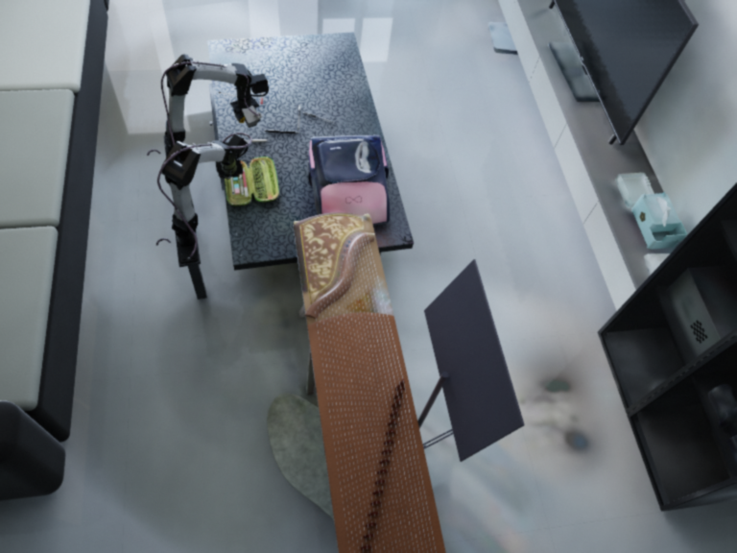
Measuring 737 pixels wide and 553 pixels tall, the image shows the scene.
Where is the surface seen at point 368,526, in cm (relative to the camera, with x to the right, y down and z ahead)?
(-0.1, 70.3, 177.7)

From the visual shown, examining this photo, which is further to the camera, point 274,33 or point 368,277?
point 274,33

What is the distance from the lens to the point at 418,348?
2808mm

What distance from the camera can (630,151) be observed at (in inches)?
117.80

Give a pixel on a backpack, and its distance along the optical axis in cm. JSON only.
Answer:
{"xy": [339, 184], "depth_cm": 248.8}

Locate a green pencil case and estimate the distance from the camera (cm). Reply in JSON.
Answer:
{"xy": [265, 186], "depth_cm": 262.2}

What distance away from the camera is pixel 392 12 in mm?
3969

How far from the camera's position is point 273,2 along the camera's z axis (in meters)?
3.914

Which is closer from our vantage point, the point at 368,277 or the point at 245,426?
the point at 368,277

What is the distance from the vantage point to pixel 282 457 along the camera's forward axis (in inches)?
98.56

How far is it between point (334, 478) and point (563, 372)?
136.1cm

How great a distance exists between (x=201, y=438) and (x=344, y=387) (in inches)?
32.81

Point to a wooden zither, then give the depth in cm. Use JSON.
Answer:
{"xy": [363, 432], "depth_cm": 193.1}

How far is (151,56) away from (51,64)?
2.590ft

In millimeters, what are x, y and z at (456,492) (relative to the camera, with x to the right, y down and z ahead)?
(348, 854, 2504)

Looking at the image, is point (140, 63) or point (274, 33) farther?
point (274, 33)

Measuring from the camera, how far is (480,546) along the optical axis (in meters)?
2.408

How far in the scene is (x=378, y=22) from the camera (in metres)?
3.909

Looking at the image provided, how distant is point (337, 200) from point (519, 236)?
3.691 ft

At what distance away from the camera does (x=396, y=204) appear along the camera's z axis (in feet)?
8.731
